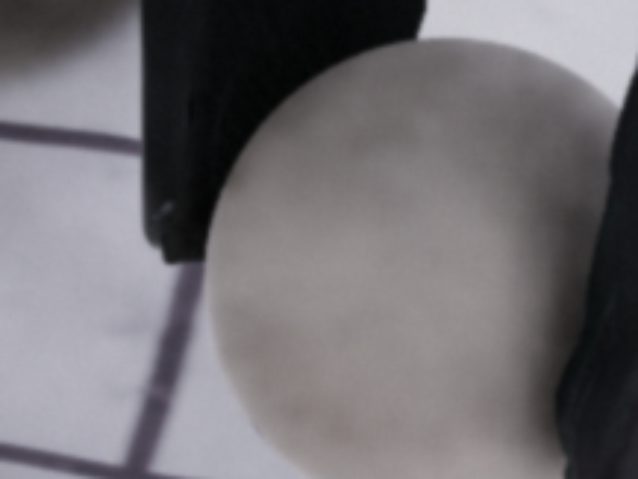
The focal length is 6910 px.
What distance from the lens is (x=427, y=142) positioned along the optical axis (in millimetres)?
554

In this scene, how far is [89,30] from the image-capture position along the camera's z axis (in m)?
0.651

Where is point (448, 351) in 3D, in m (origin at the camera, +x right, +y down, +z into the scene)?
(0.010, 0.009, 0.551)

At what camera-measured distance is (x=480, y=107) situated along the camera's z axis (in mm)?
557

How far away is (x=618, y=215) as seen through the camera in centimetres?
53.7

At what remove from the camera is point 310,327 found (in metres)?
0.555

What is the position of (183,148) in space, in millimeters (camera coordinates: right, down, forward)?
(-11, -8, 571)

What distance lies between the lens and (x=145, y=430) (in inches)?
24.22

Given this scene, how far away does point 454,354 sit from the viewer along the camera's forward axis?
0.551 metres

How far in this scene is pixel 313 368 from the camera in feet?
1.822

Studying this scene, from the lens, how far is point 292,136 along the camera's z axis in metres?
0.561
